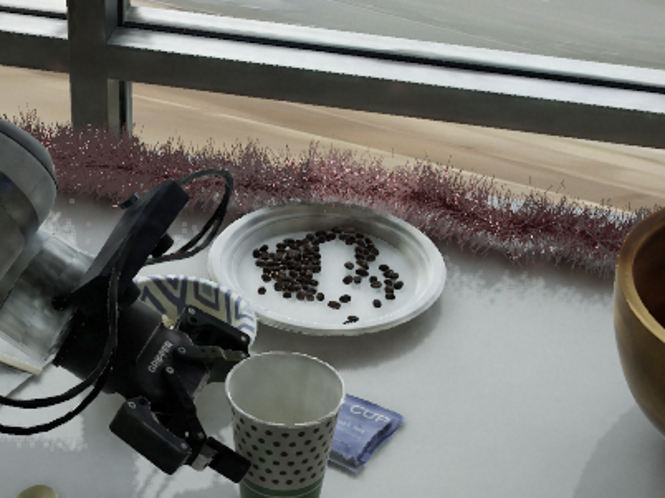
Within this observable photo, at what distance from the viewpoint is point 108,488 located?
46.76 inches

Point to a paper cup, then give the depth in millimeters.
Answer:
(272, 389), 1168 millimeters

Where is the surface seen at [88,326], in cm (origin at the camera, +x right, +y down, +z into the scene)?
(-17.9, 5.7, 111.4)

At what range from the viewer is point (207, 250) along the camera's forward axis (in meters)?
1.47

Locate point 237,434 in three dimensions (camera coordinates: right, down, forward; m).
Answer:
(-0.070, 0.136, 1.120)

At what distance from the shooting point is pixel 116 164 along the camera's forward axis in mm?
1534

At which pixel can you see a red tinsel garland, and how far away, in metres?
[382, 191], 1.503 metres

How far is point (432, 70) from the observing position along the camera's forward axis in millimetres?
1692

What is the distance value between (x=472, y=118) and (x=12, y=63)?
528 mm

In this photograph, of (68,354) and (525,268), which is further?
(525,268)

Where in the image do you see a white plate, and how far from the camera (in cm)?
(227, 265), 142.5 cm

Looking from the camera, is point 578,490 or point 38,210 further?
point 578,490

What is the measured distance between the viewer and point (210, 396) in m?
1.29

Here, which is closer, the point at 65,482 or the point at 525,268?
the point at 65,482

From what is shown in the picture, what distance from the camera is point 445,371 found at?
1.34m

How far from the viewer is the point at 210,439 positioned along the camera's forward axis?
43.91 inches

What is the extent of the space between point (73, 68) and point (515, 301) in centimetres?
60.7

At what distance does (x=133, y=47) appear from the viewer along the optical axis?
5.570 ft

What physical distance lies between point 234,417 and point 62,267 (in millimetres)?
168

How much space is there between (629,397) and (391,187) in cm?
34.9
